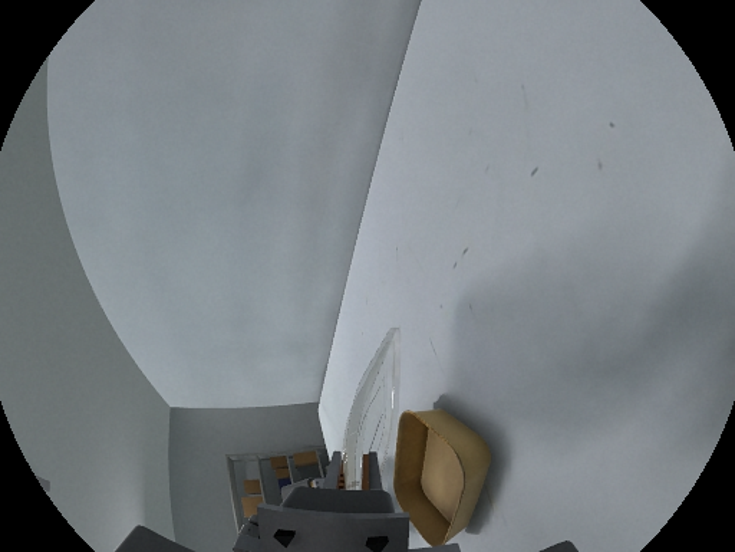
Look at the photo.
<question>Distance of the point at (450,183) from camera < 600 mm? Format: JSON</question>
<answer>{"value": true}</answer>
<question>Does the camera see the point at (527,187) from a shorter distance than the brown takeout box tray near (428,488)? Format: JSON</question>
<answer>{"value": true}</answer>
<question>Camera-to-clear takeout box lid near (362,420) range (mm)? Format: JSON</question>
<answer>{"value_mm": 92}</answer>
<question>Farther one, the point at (613,120) or the point at (224,206)? Format: JSON</question>
<answer>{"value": "point at (224,206)"}</answer>
<question>Work out how far the point at (556,158) is from the camera's viewpoint. I need it in mm. Format: JSON</question>
<answer>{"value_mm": 136}</answer>
<question>depth of the point at (437,429)
I need it in mm. Format: JSON</question>
<answer>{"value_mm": 214}</answer>
